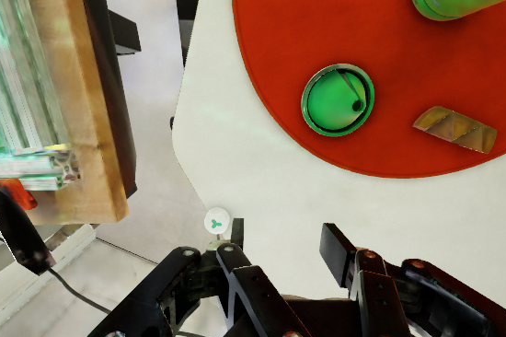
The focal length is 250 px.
pointing line of jaws within 3.8 centimeters of the small white bottle cap
Answer: Nope
Could you tell me the side and height adjustment to line the gripper up with the green cone? Answer in centimeters. Just the number. Positive means left and up.
Answer: (-5.6, 9.1)
What's the straight-line gap from fingertip to the point at x=28, y=254? Answer in centimeters. Just the number.
Answer: 26.9
Is the point at x=126, y=159 positioned to the left or right of the gripper in this frame?
Answer: left
Distance the end effector must still advance to come level with the green cone? Answer in centimeters. Just the number.
Answer: 7.3
lateral/vertical alignment correction for the point at x=505, y=115
Answer in centimeters. Just the number. Positive means left and up.
Answer: (-23.5, 7.5)
What distance along the pointing axis separates the jaws from the small white bottle cap? Answer in centimeters. Just the number.
Answer: 13.7
